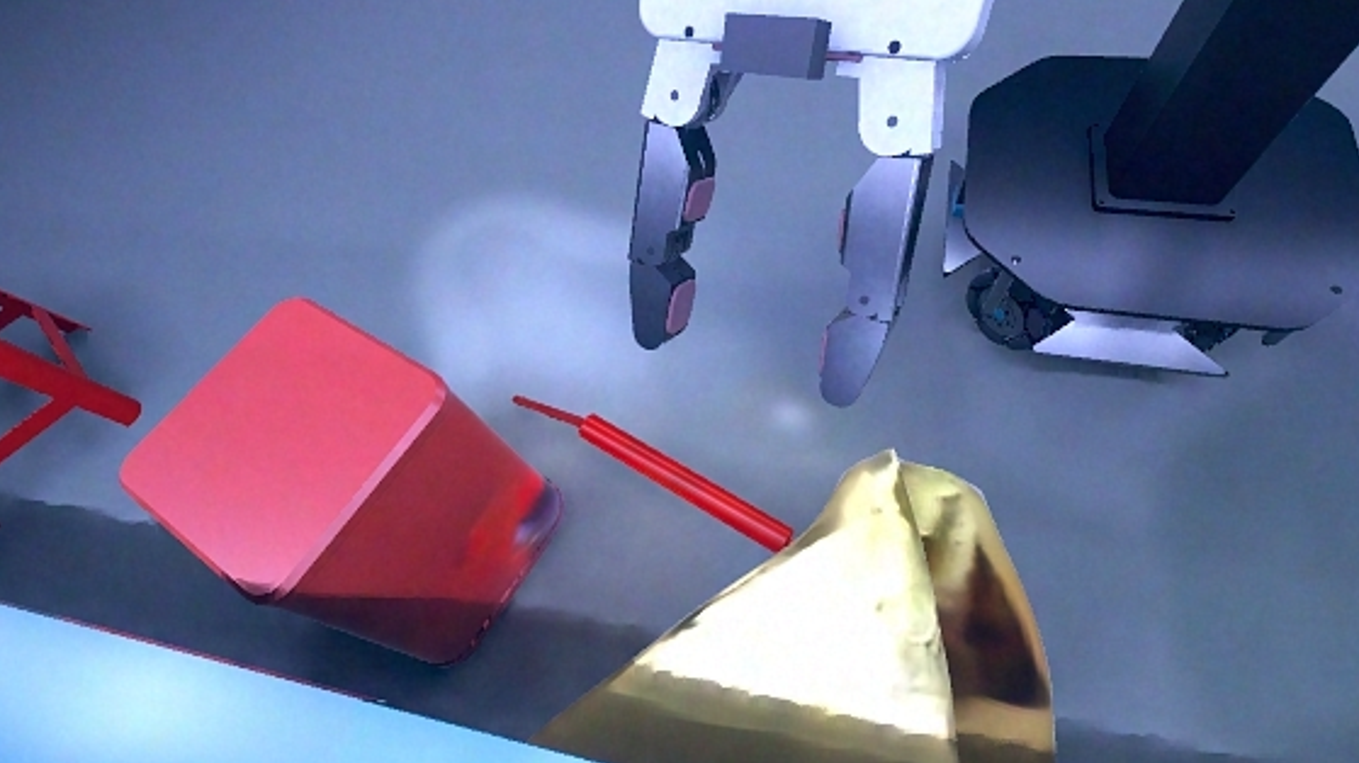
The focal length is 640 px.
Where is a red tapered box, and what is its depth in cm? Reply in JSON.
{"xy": [409, 475], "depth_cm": 73.7}
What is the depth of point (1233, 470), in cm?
99.9
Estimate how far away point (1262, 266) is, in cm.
85.7
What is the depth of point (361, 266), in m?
1.461
